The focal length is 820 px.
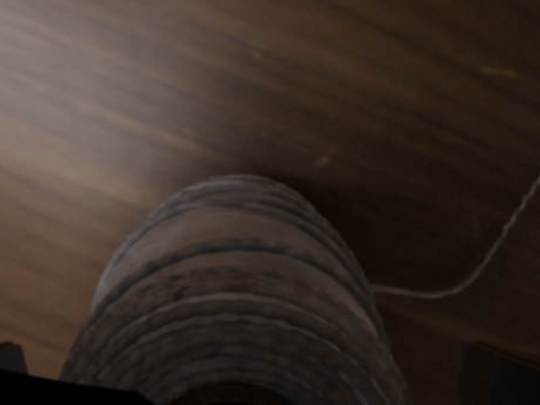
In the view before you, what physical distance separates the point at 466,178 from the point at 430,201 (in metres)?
0.010

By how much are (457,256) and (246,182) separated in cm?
6.3

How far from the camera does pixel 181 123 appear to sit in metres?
0.196

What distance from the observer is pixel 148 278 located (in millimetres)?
115

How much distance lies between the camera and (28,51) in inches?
7.54

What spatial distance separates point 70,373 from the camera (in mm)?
102

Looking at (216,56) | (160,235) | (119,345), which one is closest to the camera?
(119,345)

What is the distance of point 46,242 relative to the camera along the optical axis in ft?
0.654

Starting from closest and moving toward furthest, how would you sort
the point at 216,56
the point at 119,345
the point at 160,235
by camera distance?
the point at 119,345 < the point at 160,235 < the point at 216,56

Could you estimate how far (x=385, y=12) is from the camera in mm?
193

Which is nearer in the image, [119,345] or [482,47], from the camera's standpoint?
[119,345]

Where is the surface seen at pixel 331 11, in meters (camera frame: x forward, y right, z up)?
(0.193, 0.014, 0.045)

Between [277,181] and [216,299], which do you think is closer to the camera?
[216,299]

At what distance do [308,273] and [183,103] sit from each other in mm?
88

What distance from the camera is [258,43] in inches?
7.61

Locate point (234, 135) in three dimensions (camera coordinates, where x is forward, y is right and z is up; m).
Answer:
(0.197, -0.008, 0.016)

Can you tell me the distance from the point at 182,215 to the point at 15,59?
74 millimetres

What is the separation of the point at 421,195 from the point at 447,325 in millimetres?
34

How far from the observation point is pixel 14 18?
190 mm

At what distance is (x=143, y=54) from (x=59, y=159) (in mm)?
32

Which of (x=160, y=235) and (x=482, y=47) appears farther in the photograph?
(x=482, y=47)

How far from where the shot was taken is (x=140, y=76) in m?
0.193

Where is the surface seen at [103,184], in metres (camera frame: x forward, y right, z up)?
(0.197, -0.040, 0.004)
